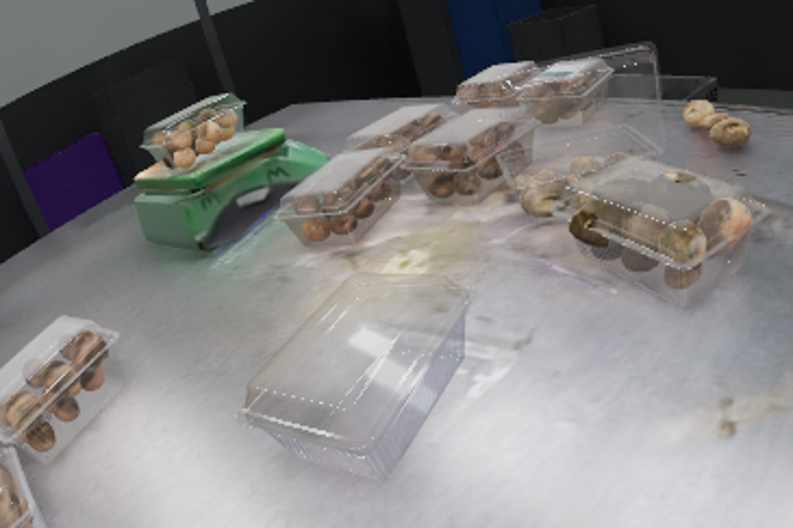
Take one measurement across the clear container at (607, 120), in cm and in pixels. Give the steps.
Real size ~ 15.7 cm
Edge pixels: (502, 150), (664, 117)
Apparent size = sqrt((664 - 502)**2 + (150 - 117)**2) = 165 px
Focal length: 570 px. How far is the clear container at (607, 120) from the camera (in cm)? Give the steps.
Depth = focal length * real size / apparent size = 570 * 15.7 / 165 = 54.2 cm
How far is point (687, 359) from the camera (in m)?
0.37
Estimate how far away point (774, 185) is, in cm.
55.3
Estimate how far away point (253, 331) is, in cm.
53.7
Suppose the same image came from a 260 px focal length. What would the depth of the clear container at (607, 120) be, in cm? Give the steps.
Depth = focal length * real size / apparent size = 260 * 15.7 / 165 = 24.7 cm
